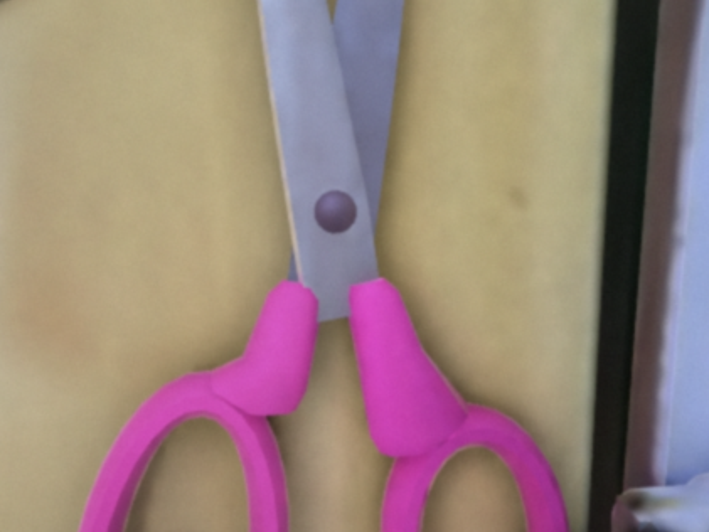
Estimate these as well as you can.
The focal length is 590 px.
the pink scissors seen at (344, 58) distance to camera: 11.5 cm.
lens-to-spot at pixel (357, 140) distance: 11.7 cm.
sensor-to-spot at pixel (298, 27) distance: 11.0 cm.
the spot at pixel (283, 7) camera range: 10.9 cm.
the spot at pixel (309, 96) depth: 11.2 cm.
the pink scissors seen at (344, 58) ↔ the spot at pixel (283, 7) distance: 1.5 cm.
